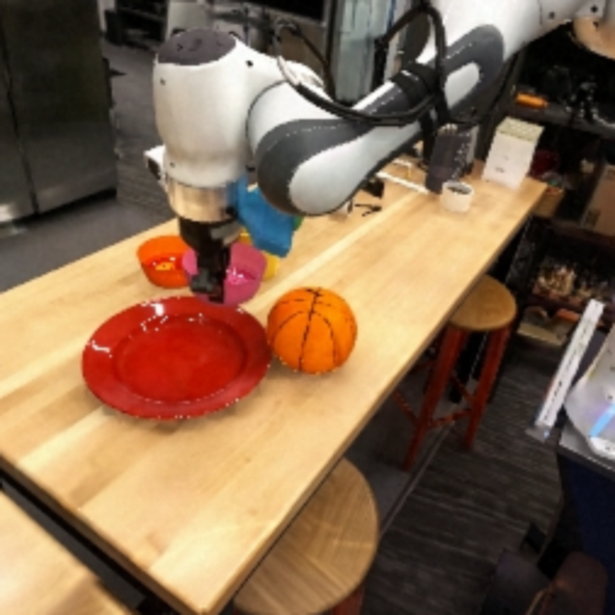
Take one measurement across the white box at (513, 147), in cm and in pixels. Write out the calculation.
Actual span ~ 20.3 cm
Opposite edges: (501, 184), (522, 121)
Apparent span = sqrt((522 - 501)**2 + (184 - 121)**2) = 66 px
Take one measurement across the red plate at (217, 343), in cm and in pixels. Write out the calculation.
Actual span ~ 25.6 cm
Opposite edges: (82, 358), (271, 358)
Apparent span = 271 - 82 = 189 px
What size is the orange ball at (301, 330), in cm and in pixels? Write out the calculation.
Actual span ~ 13.5 cm
Opposite edges: (265, 330), (357, 330)
Apparent span = 357 - 265 = 92 px
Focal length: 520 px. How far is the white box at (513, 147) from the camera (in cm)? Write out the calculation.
Distance = focal length * actual span / apparent span = 520 * 20.3 / 66 = 159.9 cm
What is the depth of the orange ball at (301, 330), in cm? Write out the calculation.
Distance = focal length * actual span / apparent span = 520 * 13.5 / 92 = 76.3 cm
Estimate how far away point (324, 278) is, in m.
1.02
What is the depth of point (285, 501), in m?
0.62
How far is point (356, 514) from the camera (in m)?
0.95
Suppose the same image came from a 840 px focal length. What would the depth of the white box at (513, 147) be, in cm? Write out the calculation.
Distance = focal length * actual span / apparent span = 840 * 20.3 / 66 = 258.4 cm
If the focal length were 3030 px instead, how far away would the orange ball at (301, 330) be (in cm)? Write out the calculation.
Distance = focal length * actual span / apparent span = 3030 * 13.5 / 92 = 444.6 cm
